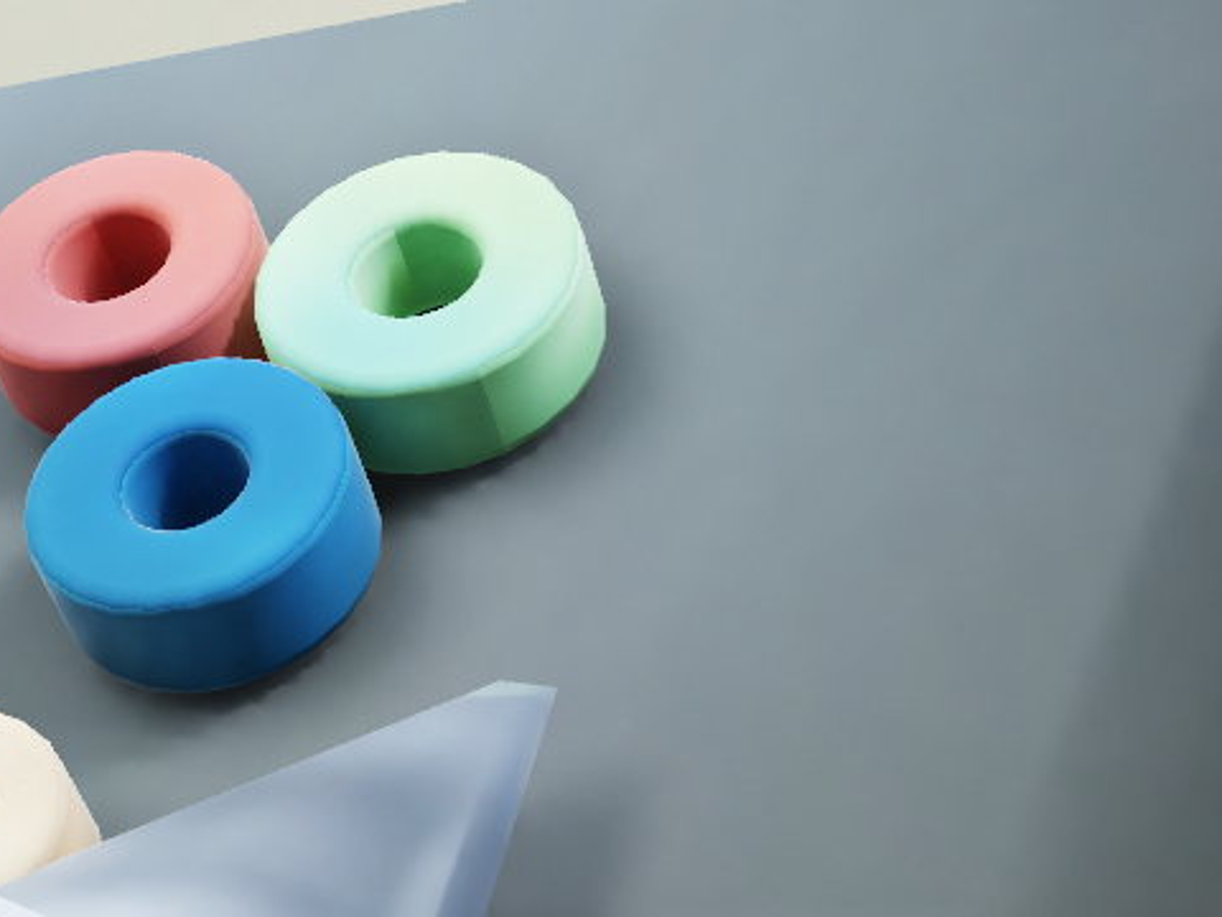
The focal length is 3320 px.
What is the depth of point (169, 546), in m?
0.346
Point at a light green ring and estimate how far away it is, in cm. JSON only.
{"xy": [400, 416], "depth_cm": 36.0}
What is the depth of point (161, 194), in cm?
38.5
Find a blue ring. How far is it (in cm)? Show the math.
Location: (133, 475)
Edge pixels: (48, 588), (361, 462)
Span in the image = sqrt((361 - 48)^2 + (588 - 462)^2) = 337 px
True span: about 3.5 cm
Depth = focal length * true span / span in the image = 3320 * 3.5 / 337 = 34.5 cm
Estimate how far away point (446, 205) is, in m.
0.374
